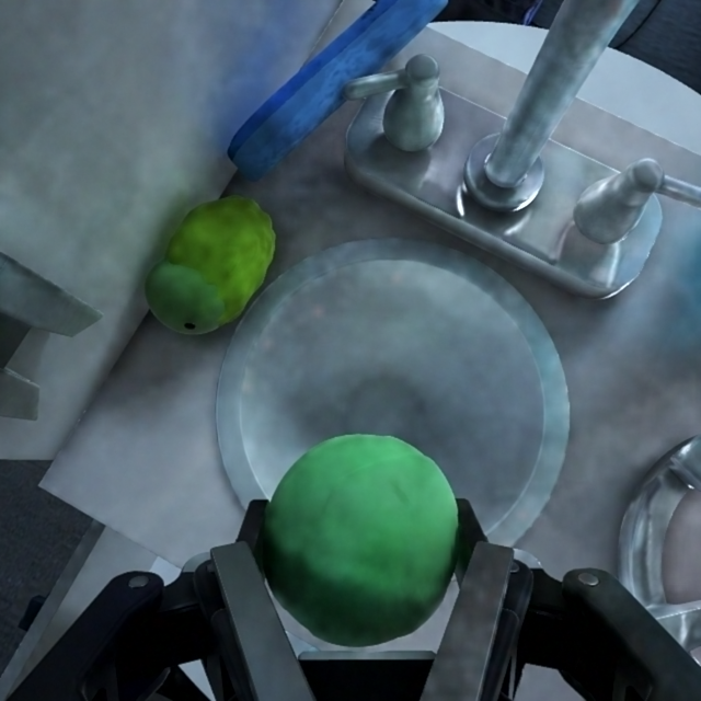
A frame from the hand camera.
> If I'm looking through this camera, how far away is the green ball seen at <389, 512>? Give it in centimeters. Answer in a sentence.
Relative to the camera, the green ball seen at <389, 512> sits at a depth of 16.4 centimeters.
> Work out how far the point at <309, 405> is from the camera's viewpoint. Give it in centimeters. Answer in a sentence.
From where the picture was taken, the point at <309, 405> is about 32.8 centimeters away.
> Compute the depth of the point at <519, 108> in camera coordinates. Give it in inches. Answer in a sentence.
The z-distance from the camera to the point at <519, 108> is 8.8 inches.
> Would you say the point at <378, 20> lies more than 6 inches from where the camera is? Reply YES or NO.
YES
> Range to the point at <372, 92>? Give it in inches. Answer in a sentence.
In this image, the depth of the point at <372, 92> is roughly 9.5 inches.
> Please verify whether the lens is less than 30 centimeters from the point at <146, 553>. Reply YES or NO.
NO
